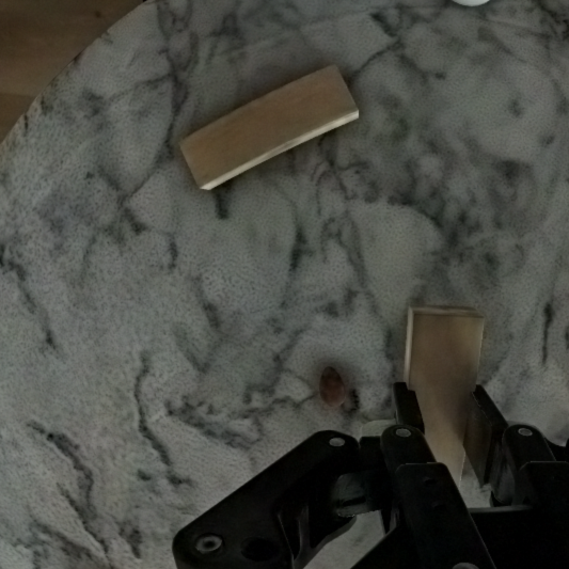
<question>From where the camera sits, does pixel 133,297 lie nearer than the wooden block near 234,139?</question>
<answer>no</answer>
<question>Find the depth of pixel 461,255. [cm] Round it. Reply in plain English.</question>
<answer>From where the picture was taken, pixel 461,255 is about 20 centimetres away.</answer>
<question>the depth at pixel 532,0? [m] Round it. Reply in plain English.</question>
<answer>The camera sees pixel 532,0 at a depth of 0.17 metres.</answer>
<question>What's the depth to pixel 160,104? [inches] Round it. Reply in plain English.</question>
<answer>Pixel 160,104 appears at a camera distance of 8 inches.</answer>
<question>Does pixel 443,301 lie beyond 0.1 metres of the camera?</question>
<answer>yes</answer>
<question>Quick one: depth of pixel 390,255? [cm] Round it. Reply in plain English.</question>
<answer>The range from the camera to pixel 390,255 is 20 centimetres.</answer>
